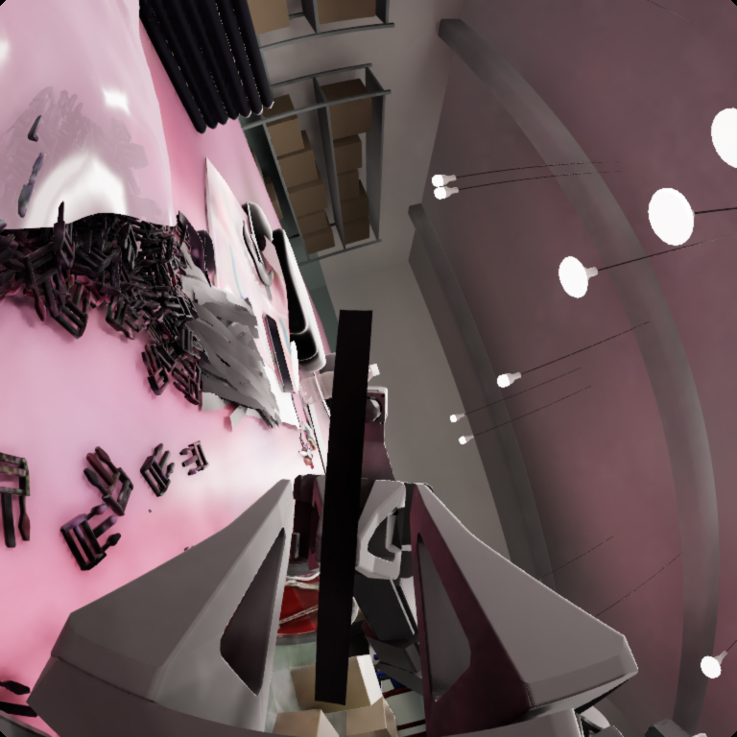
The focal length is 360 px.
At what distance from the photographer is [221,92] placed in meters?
0.445

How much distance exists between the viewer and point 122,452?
16.8 cm

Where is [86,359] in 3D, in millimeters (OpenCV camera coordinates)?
(-159, -5, 157)

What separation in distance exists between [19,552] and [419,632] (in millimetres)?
145

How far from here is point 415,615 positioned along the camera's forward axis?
0.335m

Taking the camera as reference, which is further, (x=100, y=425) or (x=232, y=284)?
(x=232, y=284)

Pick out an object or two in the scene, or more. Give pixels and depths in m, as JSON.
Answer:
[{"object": "black strap", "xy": [335, 626], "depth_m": 0.143}, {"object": "loose black buckle", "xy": [118, 505], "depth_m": 0.141}]

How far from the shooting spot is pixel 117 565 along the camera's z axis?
0.126m

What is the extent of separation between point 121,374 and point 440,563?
8.51 inches

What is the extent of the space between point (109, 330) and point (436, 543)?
22.5 cm

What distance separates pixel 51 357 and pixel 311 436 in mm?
686

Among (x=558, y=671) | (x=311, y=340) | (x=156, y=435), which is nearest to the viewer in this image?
(x=558, y=671)

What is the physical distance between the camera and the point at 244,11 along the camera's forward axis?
12.09 inches

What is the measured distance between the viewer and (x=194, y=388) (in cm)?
29.2

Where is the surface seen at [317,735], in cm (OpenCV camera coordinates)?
(-21.9, 156.3, 92.5)

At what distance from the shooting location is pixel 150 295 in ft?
0.735

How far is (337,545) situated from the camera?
6.02 inches

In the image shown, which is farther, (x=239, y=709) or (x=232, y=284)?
(x=232, y=284)
